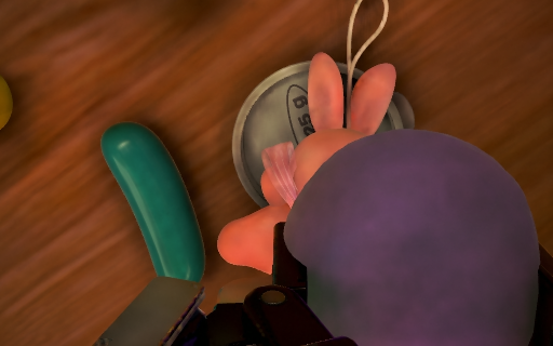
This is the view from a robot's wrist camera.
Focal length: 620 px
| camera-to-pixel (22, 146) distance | 0.250m |
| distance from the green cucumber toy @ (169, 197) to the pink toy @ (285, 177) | 0.047m |
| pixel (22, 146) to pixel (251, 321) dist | 0.171m |
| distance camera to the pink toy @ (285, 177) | 0.218m |
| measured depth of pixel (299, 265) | 0.137m |
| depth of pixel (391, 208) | 0.130m |
